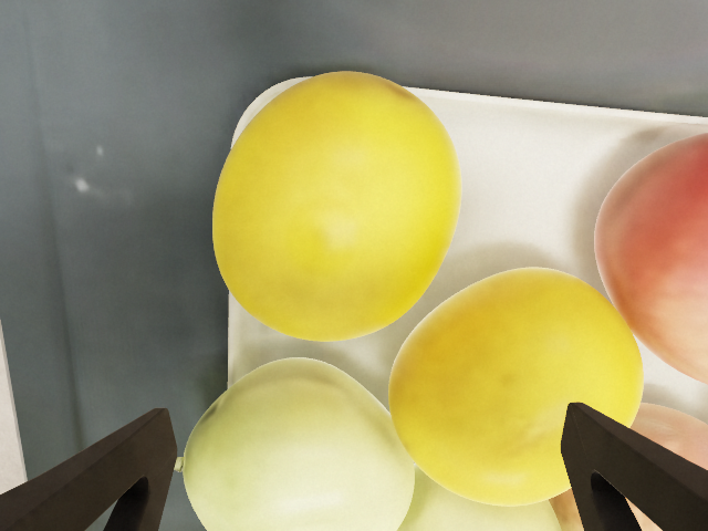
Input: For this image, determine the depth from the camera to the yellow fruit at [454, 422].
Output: 158 mm
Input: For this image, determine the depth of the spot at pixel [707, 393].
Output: 221 mm
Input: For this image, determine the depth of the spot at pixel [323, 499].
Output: 168 mm
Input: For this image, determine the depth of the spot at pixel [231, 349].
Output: 209 mm
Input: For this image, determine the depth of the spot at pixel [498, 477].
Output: 155 mm
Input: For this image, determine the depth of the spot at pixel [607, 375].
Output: 150 mm
